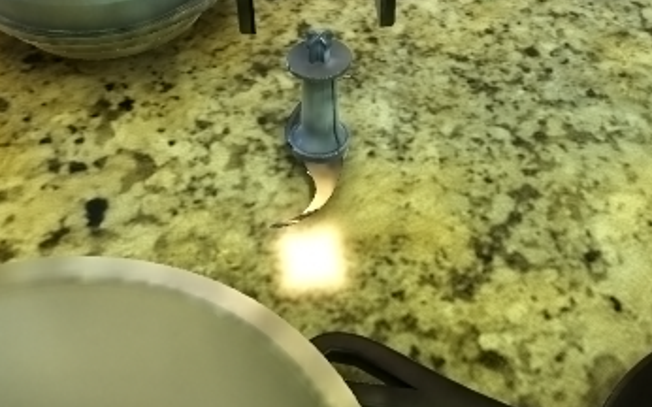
Q: Tell me how far into the scene the spot at pixel [70, 319] sits, measured from the camera.
a: 18.9 centimeters
b: 40.6 centimeters
A: a
Q: Is it the case that the food processor blade near [313, 147] is closer to the camera than the spot at pixel [138, 289]?
a: No
b: Yes
A: a
Q: What's the distance to the spot at pixel [159, 16] from the camera position?
a: 86.8 centimeters
b: 40.6 centimeters
c: 19.0 centimeters
A: b
Q: With the spot at pixel [170, 381] as zero, what's the depth of the spot at pixel [313, 123]?
a: 16.6 centimeters
b: 52.6 centimeters
c: 29.6 centimeters
A: a
Q: I want to know how far the spot at pixel [144, 4] is from the camera.
a: 170.5 centimeters
b: 82.4 centimeters
c: 39.8 centimeters
d: 19.2 centimeters
A: c
Q: Distance of the spot at pixel [649, 381] from the lens?
a: 44.3 centimeters
b: 27.9 centimeters
A: b
Q: Give me the direct distance from the food processor blade near [313, 147] to the spot at pixel [170, 381].
a: 13.0 centimeters
b: 18.9 centimeters
A: b
Q: Find the real distance, not the image one, between the spot at pixel [138, 289] and the spot at pixel [313, 123].
a: 56.0 centimeters
b: 18.9 centimeters
c: 32.6 centimeters
d: 11.0 centimeters
A: b
